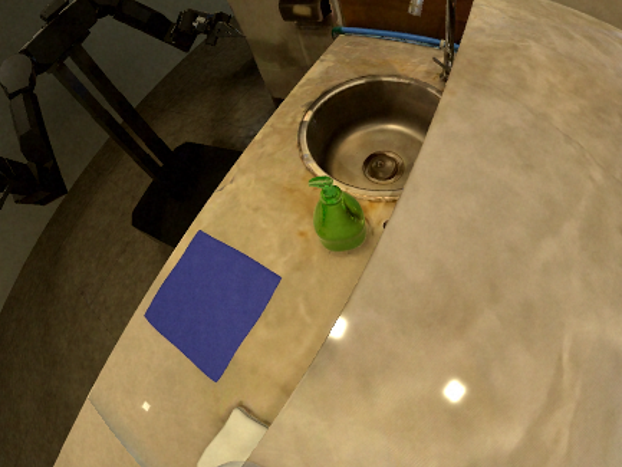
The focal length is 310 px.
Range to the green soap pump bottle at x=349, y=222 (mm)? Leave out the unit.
477

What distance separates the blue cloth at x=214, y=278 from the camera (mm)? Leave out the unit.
589

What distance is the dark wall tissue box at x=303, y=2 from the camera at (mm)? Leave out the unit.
812

